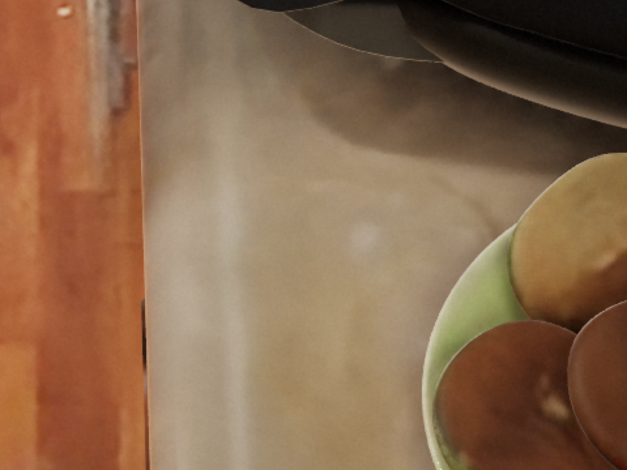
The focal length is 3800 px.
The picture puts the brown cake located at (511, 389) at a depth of 1.25 meters.
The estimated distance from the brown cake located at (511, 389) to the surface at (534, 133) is 0.14 meters.
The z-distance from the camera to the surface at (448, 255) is 1.31 meters.
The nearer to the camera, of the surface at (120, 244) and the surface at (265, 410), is the surface at (265, 410).
